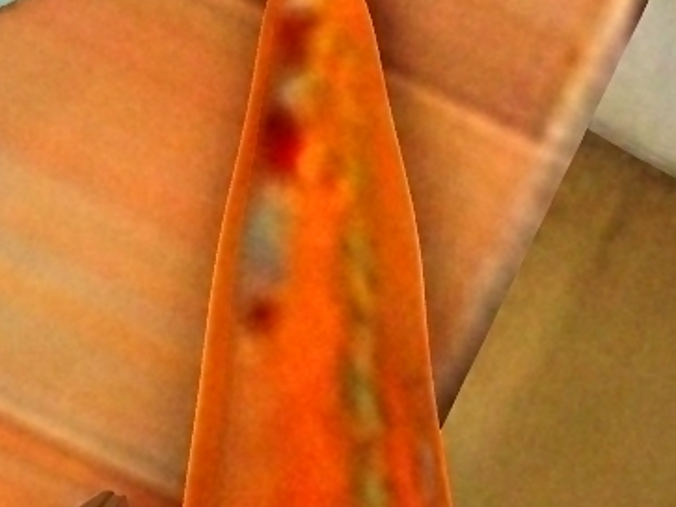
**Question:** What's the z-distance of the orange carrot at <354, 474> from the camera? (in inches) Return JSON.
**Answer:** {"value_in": 4.3}

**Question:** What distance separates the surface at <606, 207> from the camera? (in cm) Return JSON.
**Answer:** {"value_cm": 24.0}

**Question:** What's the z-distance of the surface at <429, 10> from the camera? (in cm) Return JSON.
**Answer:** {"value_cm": 13.8}

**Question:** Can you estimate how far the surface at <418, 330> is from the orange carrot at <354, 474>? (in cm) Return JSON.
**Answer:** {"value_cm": 1.8}

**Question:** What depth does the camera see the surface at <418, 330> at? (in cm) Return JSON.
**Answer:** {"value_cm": 12.0}

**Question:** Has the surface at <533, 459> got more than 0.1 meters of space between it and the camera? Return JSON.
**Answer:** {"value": true}

